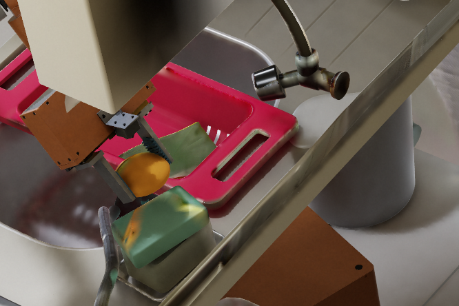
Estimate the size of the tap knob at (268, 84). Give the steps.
Real span ≈ 4.3 cm
Endpoints: (264, 68), (273, 99)
Span in pixels = √((273 - 264)² + (99 - 68)²) = 32 px
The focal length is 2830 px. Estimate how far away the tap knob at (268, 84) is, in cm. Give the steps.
Depth = focal length · real span / span in pixels = 2830 · 4.3 / 32 = 380.3 cm
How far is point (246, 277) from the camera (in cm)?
462.5
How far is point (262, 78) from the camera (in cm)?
370.0
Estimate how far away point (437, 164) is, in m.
5.099
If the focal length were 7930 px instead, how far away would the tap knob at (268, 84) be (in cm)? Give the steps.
Depth = focal length · real span / span in pixels = 7930 · 4.3 / 32 = 1065.6 cm
